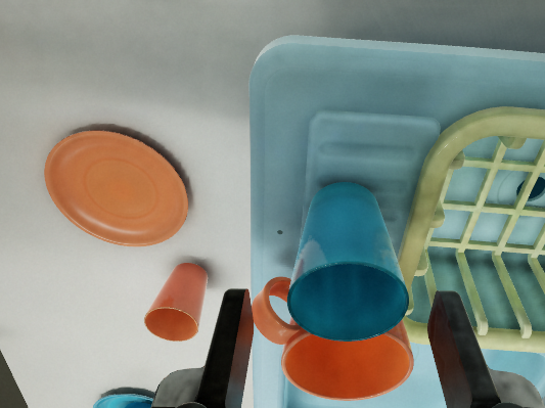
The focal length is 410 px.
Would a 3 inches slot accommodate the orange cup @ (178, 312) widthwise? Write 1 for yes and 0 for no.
1
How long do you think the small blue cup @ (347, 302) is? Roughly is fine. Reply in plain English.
From one end to the other, the small blue cup @ (347, 302) is roughly 2 inches.
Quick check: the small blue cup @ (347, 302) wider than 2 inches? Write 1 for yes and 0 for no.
0
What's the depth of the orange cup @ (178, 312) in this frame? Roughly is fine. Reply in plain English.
From the viewpoint of this photo, the orange cup @ (178, 312) is 13 inches away.
